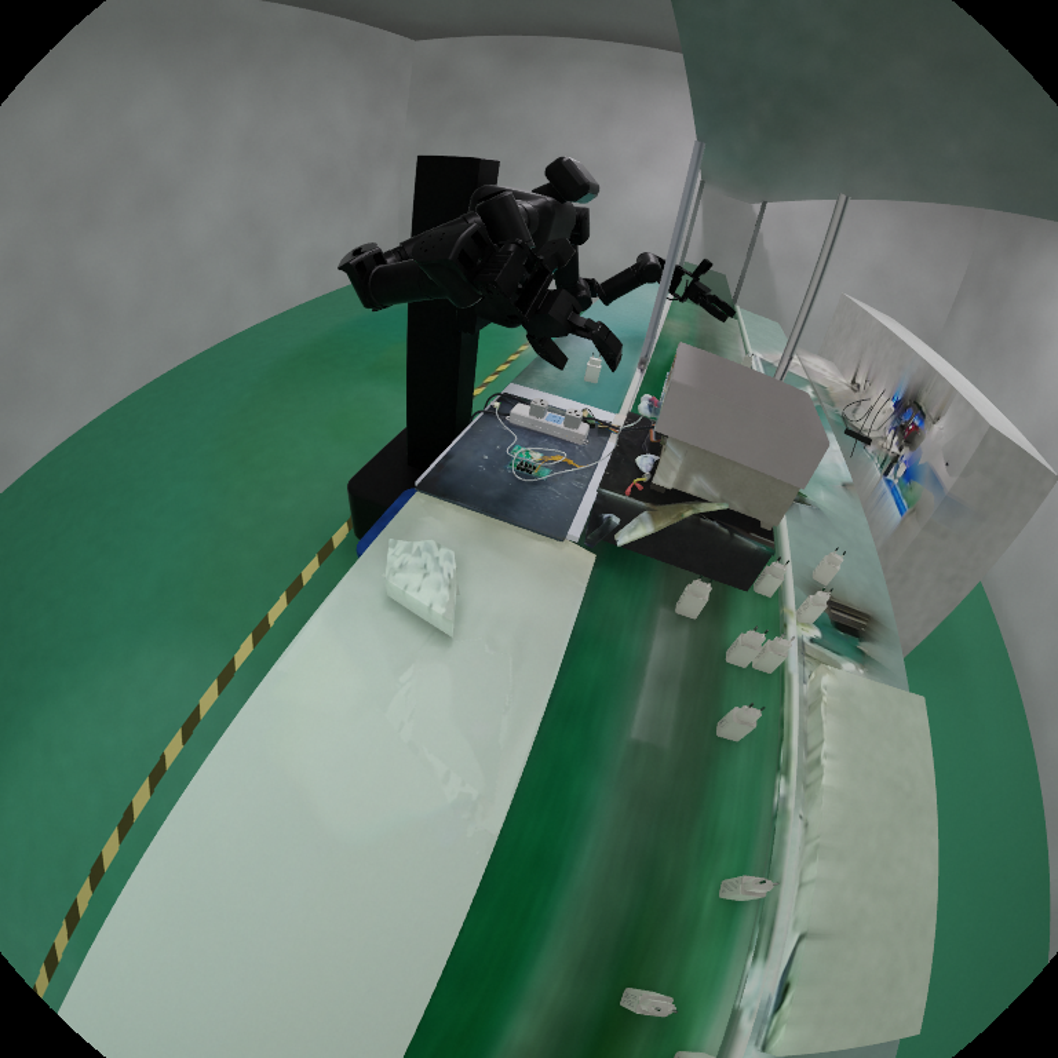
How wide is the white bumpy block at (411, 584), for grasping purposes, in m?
0.109 metres

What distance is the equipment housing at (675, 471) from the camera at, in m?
0.751 metres

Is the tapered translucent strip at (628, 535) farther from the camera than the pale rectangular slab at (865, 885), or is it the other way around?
the tapered translucent strip

